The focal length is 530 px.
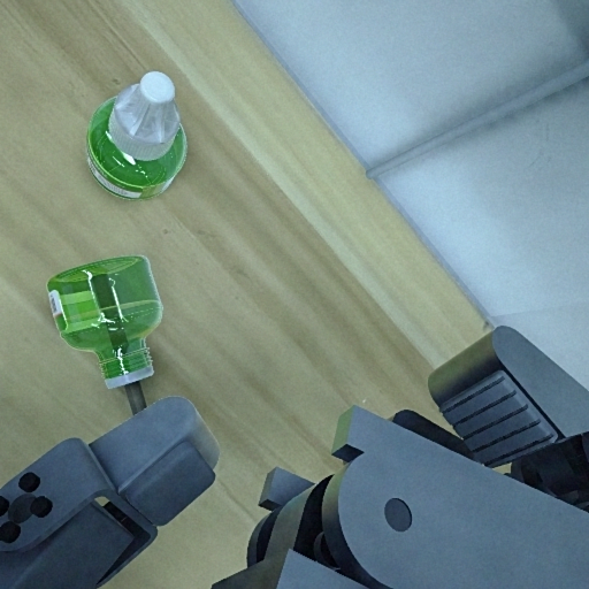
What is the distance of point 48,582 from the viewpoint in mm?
113

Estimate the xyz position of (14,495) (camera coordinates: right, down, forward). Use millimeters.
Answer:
(-60, 43, 114)

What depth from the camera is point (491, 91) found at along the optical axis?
251 mm

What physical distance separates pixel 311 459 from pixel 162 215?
0.509 feet

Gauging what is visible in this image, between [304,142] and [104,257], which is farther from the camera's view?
[304,142]

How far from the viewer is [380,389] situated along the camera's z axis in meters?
0.321

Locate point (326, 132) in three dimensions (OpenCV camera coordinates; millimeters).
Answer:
(20, -100, 330)

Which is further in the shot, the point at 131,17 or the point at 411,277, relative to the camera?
the point at 411,277

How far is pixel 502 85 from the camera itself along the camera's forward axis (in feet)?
0.807

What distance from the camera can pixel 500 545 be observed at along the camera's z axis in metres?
0.052

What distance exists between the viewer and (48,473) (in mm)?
116

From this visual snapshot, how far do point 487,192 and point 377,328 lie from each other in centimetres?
10.0

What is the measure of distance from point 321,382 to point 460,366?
188 millimetres

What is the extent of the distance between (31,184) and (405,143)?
0.655ft

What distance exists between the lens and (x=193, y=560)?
263 millimetres

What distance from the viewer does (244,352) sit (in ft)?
0.947

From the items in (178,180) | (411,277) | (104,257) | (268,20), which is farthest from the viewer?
(411,277)
